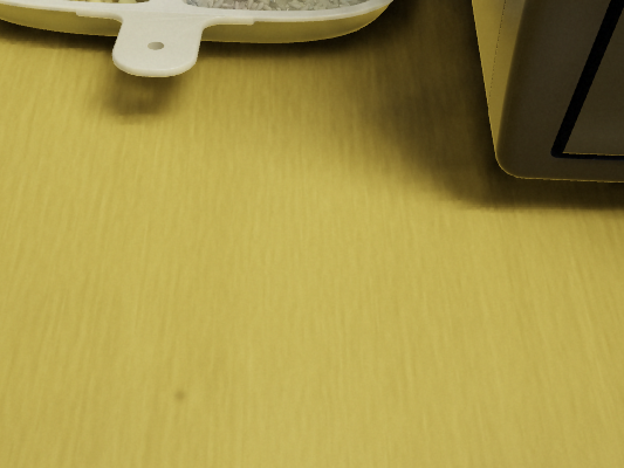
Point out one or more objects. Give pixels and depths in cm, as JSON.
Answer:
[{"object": "white compartment tray", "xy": [177, 35], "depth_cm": 25.3}]

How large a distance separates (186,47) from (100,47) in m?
0.049

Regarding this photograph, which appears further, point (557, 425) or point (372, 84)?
point (372, 84)

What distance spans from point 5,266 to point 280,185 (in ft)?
0.254

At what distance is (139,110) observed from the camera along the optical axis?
0.266 meters

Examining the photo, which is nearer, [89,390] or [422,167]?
[89,390]

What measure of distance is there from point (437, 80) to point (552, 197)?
5.7 centimetres

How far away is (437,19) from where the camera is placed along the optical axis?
0.302 metres

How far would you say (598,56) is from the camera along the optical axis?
0.649 feet

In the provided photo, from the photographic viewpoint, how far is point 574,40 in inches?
7.56

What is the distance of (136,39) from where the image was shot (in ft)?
0.819

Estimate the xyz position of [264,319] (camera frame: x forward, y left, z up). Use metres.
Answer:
(0.221, 0.012, -0.022)

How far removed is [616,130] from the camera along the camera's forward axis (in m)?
0.214

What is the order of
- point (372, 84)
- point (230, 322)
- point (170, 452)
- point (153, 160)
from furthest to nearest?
point (372, 84) > point (153, 160) > point (230, 322) > point (170, 452)

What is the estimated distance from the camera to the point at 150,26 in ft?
0.840

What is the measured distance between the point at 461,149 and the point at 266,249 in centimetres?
7.1

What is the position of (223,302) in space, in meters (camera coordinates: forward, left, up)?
(0.224, 0.023, -0.018)

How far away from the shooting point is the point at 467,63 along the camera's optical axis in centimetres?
28.8
